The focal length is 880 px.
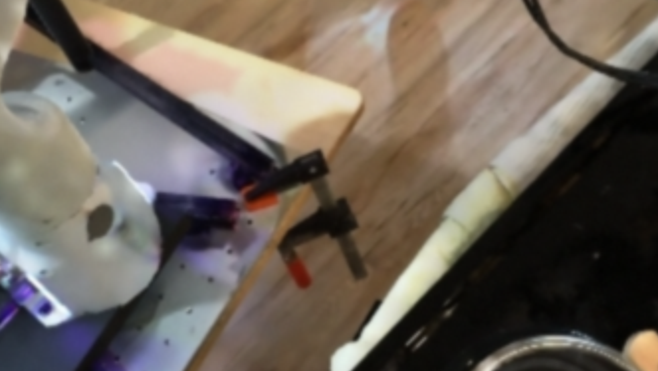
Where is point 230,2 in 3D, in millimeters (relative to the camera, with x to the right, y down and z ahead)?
(-262, -489, 2352)

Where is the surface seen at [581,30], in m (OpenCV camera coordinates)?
(0.590, -0.362, 2.057)

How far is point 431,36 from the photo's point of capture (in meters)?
2.142

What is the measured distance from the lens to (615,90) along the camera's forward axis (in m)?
0.932

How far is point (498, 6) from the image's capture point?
2150 millimetres

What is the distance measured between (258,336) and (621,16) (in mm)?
1111

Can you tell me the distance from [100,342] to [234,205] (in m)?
0.206

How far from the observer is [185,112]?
108.0 centimetres

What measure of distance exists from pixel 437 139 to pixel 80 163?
1264mm

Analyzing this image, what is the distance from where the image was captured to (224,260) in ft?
3.195

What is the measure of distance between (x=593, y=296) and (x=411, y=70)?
4.617 feet

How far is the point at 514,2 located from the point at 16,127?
5.423 feet

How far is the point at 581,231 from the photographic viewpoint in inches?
30.43

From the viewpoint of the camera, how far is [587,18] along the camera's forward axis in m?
2.073

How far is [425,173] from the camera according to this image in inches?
75.96

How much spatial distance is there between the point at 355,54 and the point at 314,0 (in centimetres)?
23.2

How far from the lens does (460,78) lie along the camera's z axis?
2.053m

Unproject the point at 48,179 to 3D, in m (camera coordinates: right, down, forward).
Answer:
(-0.243, -0.005, 0.765)
